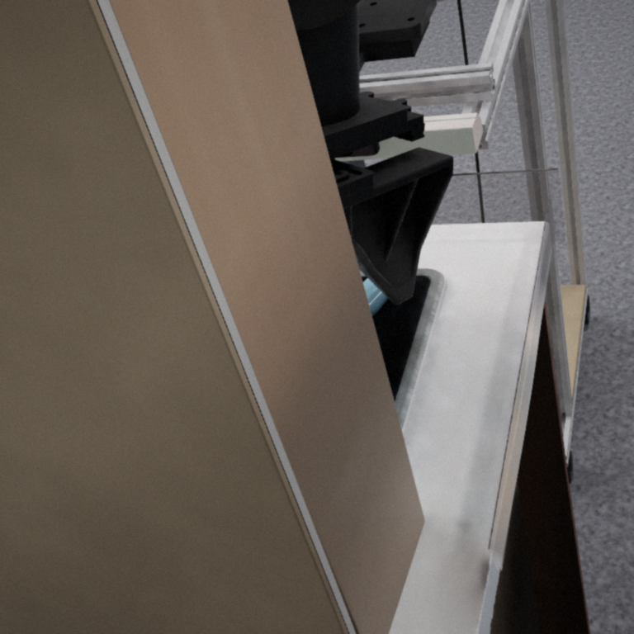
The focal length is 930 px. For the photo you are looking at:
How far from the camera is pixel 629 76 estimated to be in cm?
191.3

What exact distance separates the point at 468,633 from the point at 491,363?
0.466 feet

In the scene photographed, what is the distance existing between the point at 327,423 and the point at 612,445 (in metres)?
0.994

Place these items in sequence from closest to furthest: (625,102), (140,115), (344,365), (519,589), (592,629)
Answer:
1. (140,115)
2. (344,365)
3. (519,589)
4. (592,629)
5. (625,102)

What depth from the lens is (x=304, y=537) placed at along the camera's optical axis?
276 mm

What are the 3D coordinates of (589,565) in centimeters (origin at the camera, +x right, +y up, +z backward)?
(31.3, -28.7, -107.3)

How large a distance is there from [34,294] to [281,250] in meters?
0.066

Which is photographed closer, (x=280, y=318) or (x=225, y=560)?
(x=280, y=318)

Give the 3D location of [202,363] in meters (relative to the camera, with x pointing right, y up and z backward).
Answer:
(-0.029, -0.012, -0.236)

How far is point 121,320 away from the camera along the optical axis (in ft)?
0.767

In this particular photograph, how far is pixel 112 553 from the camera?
31.5 cm

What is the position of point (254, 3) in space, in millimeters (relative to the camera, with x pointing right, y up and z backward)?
(-16, 78, -232)

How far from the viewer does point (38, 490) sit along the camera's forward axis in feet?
0.989

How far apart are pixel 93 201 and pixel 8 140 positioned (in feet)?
0.072

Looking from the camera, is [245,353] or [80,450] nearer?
[245,353]

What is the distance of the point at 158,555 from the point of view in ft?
1.009

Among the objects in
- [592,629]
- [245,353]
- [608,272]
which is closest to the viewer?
[245,353]

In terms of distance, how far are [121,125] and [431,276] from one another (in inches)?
12.67

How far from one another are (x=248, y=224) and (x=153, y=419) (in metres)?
0.062

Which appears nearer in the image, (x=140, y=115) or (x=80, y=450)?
(x=140, y=115)

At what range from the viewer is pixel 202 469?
267 millimetres

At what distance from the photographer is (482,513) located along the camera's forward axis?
14.84 inches

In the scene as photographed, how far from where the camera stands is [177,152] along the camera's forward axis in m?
0.211
